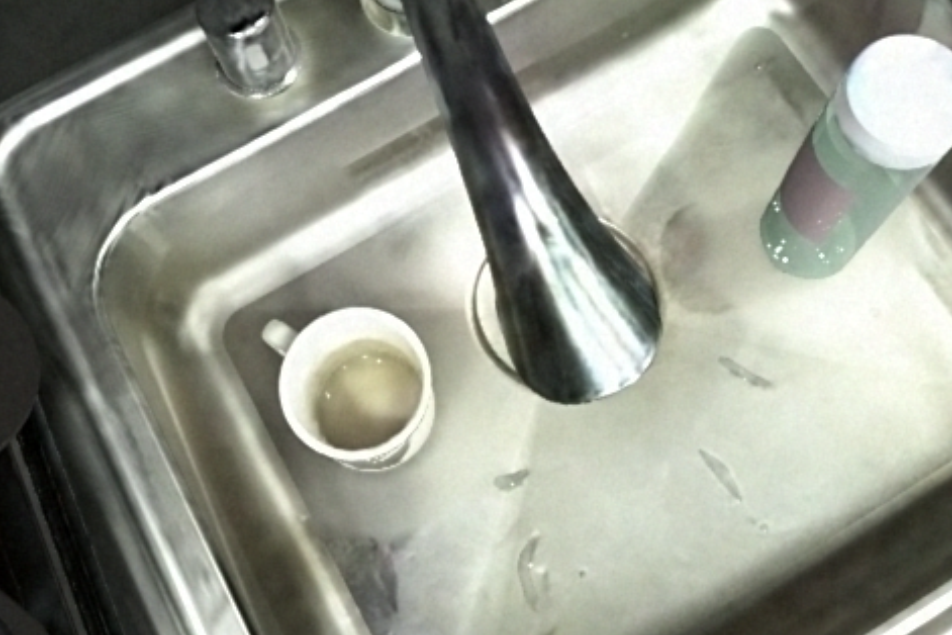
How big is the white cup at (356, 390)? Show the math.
Actual span ~ 8.1 cm
Edges: (281, 403), (430, 378)
Apparent span = sqrt((430 - 281)**2 + (403 - 378)**2) = 151 px
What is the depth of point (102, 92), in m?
0.640
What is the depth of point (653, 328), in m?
0.392
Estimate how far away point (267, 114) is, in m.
0.629
